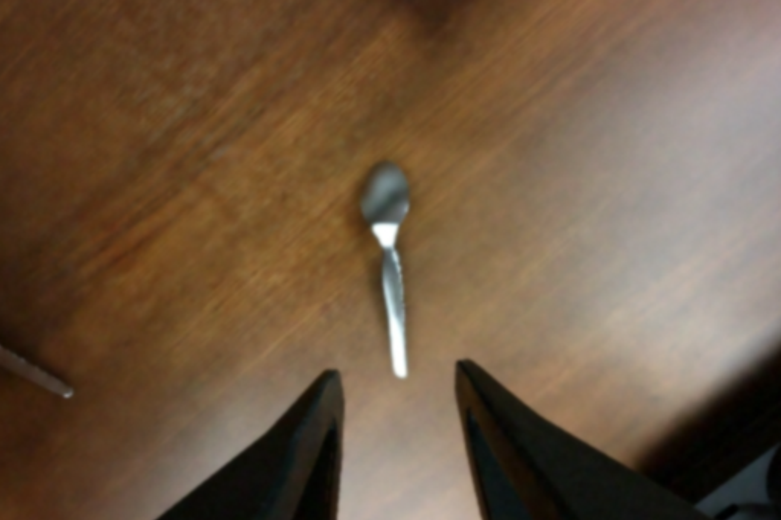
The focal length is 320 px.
- closer to fingertips, the point at 394,83 vs the point at 296,35: The point at 394,83.
- end effector to the point at 620,353 axial: 8.5 cm.
- the point at 620,353 side-to-side offset relative to the gripper: 14.4 cm to the right.
